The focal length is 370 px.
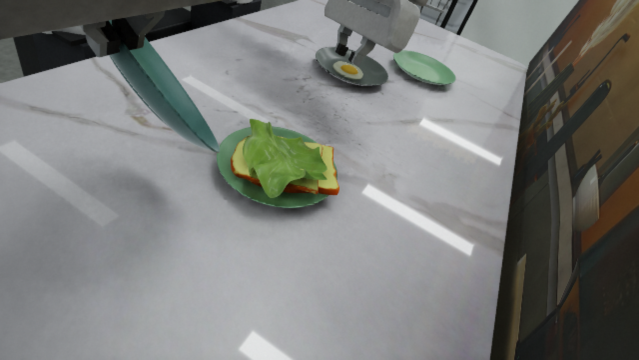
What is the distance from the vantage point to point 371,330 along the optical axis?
411 mm

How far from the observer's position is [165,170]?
1.651ft

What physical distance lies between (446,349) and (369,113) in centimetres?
48.6

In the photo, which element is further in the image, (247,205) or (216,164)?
(216,164)

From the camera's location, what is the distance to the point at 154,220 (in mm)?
440

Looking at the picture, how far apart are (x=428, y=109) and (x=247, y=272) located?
0.62 meters

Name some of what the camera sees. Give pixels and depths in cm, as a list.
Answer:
- green plate [411,62]: 104.3 cm
- green lettuce [283,157]: 52.2 cm
- teal plate [163,83]: 41.3 cm

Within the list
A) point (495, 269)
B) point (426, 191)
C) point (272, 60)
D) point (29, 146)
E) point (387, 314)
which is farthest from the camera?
point (272, 60)

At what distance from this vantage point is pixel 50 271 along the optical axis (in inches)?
14.37

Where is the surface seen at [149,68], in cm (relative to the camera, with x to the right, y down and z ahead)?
(-18.4, -12.0, 40.0)

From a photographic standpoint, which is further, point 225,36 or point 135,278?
point 225,36

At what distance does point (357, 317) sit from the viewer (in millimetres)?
419

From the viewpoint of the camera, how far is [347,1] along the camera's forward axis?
641 mm

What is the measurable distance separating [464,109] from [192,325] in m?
0.80

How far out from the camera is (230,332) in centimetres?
36.8

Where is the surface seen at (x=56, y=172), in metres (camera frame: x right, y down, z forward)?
(-0.321, -0.009, 0.453)

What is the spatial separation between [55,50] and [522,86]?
1236 millimetres

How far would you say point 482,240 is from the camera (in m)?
0.57
